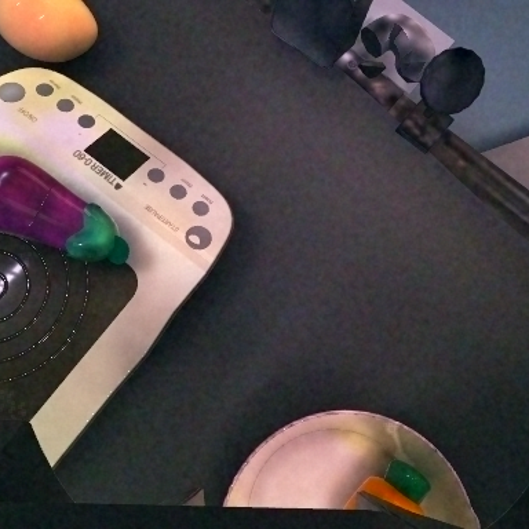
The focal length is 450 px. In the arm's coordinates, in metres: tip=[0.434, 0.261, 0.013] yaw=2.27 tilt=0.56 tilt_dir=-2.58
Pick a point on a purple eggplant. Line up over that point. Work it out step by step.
Purple eggplant: pixel (80, 230)
Spot straight below the gripper: (264, 449)
Error right in the picture: about -0.083 m
Error up in the picture: about 0.099 m
Picture right, in the arm's axes = (cos(yaw), sin(yaw)) = (cos(2.27), sin(2.27)) = (-0.644, 0.765)
Picture up, in the arm's axes = (-sin(yaw), cos(yaw)) = (-0.765, -0.644)
Move = error right * picture right + error up * picture up = -0.083 * (-0.644, 0.765) + 0.099 * (-0.765, -0.644) = (-0.022, -0.127) m
Target = tip + move = (0.434, 0.261) + (-0.022, -0.127) = (0.412, 0.134) m
Length of the move = sqrt((-0.022)^2 + (-0.127)^2) = 0.129 m
Lined up before the move (within 0.02 m)? 0.129 >= 0.02, so no
